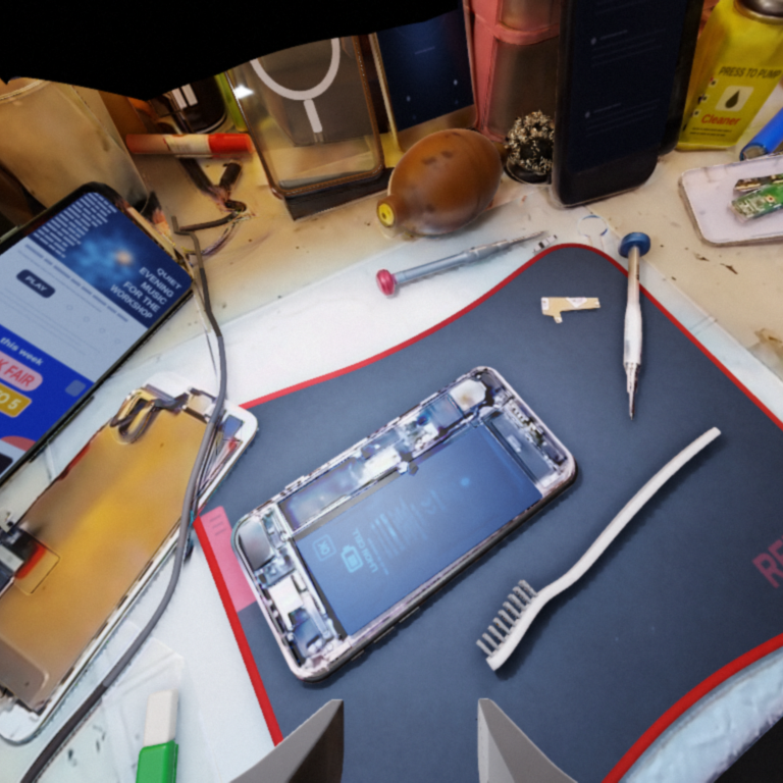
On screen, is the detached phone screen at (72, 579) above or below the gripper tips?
above
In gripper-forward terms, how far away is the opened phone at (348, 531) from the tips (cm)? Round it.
10 cm
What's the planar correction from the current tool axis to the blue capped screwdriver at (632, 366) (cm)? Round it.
right: 12 cm, up: 9 cm
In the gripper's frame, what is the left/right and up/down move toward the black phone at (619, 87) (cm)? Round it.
right: 12 cm, up: 26 cm
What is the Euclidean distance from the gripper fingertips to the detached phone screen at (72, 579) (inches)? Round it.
7 in
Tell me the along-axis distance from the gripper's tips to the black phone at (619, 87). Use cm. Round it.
17 cm
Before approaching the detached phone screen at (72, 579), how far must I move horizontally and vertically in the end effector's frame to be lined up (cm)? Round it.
left: 15 cm, down: 1 cm
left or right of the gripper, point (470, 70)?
right
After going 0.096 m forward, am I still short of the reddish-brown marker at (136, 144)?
yes
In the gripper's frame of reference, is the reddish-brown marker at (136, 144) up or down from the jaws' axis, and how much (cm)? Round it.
up: 25 cm
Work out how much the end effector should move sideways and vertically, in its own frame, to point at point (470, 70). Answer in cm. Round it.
right: 3 cm, up: 30 cm
